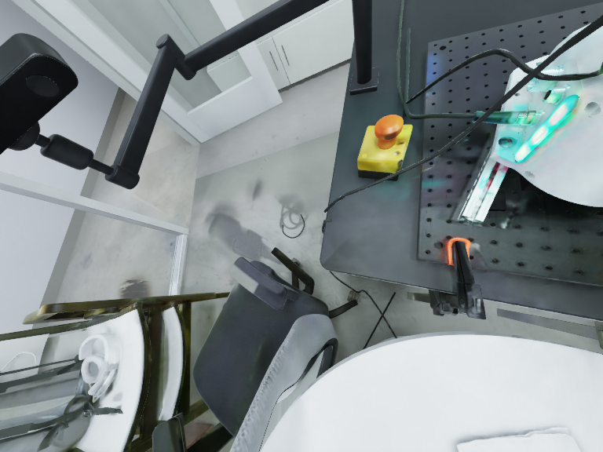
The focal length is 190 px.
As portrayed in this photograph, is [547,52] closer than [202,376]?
Yes

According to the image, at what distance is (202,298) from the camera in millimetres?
1055

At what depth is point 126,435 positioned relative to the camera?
1.939ft

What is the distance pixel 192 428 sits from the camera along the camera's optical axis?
1060 mm

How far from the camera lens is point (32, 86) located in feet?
0.529

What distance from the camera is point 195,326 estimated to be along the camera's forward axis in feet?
4.299

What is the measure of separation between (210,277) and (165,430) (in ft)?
3.084

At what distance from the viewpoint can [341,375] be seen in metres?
0.328

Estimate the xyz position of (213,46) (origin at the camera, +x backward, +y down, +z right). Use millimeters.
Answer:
(-340, -328, -160)

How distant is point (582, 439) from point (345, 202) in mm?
425

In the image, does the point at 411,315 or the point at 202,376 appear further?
the point at 411,315

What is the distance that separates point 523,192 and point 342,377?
399mm

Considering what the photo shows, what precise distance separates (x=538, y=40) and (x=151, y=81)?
652 mm

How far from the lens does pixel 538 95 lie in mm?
233

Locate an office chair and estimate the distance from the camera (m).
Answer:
(281, 358), 0.277 m

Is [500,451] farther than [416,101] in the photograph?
No

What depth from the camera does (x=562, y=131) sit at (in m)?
0.185

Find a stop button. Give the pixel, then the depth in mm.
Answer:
(377,156), 308 mm

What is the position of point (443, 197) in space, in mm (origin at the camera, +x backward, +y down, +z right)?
(-293, -45, 224)
